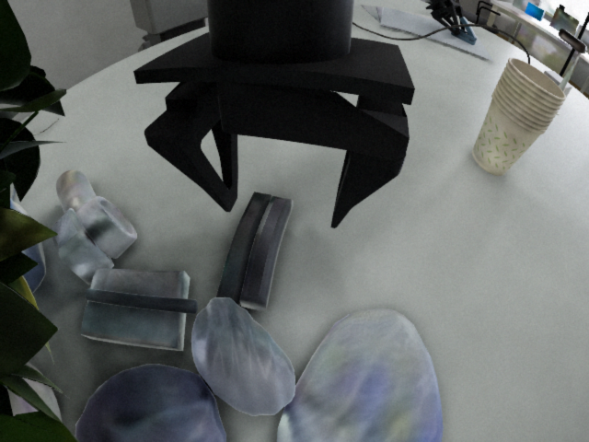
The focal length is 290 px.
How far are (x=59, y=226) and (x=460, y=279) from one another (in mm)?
340

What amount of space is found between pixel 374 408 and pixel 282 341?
0.262 ft

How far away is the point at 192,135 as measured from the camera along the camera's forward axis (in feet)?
0.396

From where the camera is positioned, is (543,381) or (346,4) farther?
(543,381)

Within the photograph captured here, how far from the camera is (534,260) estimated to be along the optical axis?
9.09 inches

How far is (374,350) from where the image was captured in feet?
0.577

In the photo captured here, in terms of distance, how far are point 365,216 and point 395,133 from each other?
16.8 cm

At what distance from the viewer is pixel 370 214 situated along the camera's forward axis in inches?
10.09

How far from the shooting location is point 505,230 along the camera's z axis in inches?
9.86

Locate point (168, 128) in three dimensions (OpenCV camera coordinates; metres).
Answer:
(-0.054, -0.040, 0.113)

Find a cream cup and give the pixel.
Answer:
(518, 92)

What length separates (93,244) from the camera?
0.618ft

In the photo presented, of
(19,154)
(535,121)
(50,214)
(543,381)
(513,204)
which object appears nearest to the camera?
(19,154)

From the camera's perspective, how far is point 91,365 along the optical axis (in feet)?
0.558

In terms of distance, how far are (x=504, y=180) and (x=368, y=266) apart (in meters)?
0.229

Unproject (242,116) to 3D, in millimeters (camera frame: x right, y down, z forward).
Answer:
(-19, -38, 99)

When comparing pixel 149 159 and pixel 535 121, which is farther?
pixel 149 159

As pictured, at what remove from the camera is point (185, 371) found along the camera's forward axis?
0.535 ft

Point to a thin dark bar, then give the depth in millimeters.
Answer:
(113, 297), 173 millimeters
